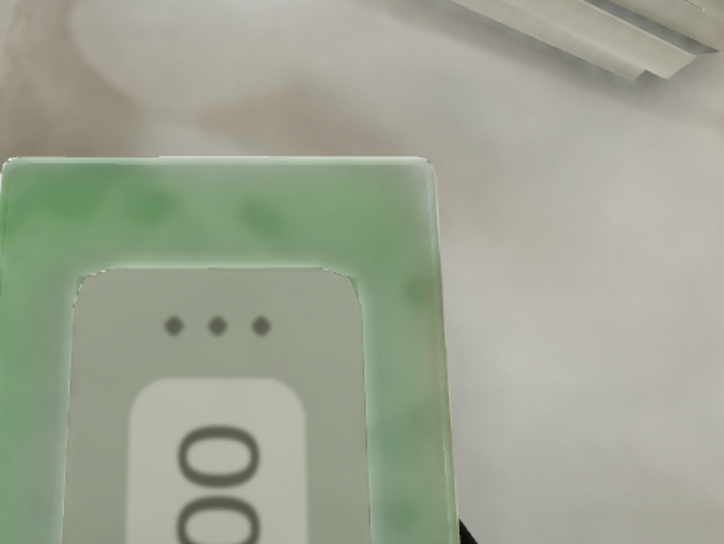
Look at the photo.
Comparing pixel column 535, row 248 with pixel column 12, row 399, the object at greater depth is pixel column 535, row 248.
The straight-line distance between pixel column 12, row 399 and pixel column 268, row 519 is three centimetres.
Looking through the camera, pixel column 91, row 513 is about eleven centimetres away.
